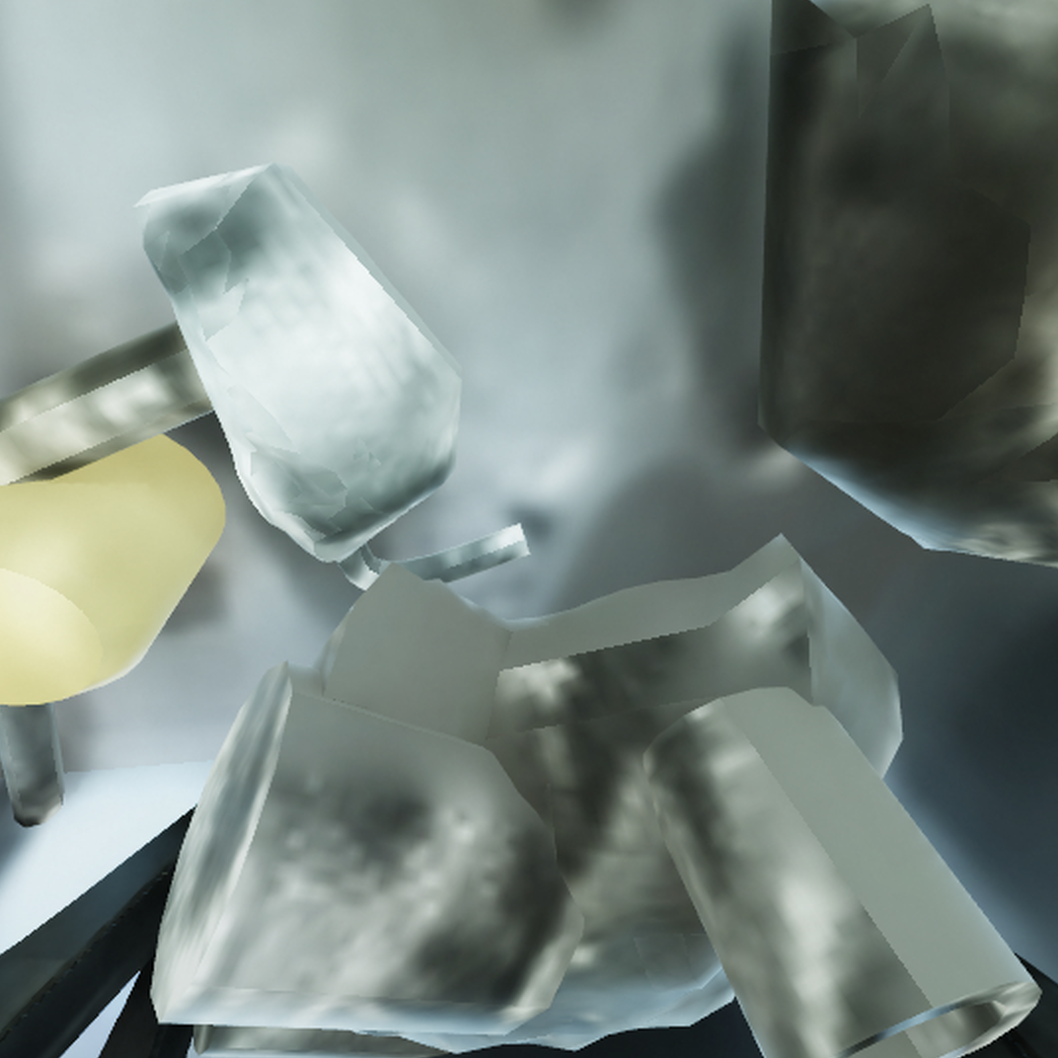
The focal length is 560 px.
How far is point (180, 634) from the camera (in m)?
0.103
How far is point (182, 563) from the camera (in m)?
0.077
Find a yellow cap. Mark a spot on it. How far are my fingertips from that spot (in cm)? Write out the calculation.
Where the fingertips would meet: pixel (507, 811), depth ≈ 9.7 cm
Yellow cap: pixel (50, 603), depth ≈ 6.2 cm
Forward = object depth - fingertip depth = 6.2 - 9.7 = -3.5 cm
Right of the fingertips ≈ -5.1 cm
Down from the fingertips ≈ -3.8 cm
Straight-line distance = sqrt(forward^2 + right^2 + down^2) = sqrt((-3.5)^2 + (-5.1)^2 + (-3.8)^2) = 7.3 cm
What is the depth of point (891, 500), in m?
0.066
